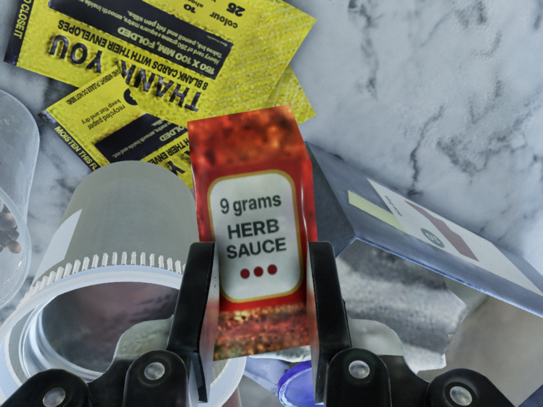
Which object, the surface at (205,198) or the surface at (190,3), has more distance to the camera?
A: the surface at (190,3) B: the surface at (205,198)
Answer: A
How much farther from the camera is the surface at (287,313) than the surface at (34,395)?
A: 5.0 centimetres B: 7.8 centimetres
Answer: A
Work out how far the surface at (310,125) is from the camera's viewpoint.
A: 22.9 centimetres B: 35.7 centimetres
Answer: B
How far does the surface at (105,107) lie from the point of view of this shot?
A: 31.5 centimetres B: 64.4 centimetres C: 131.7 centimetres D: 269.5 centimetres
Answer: A
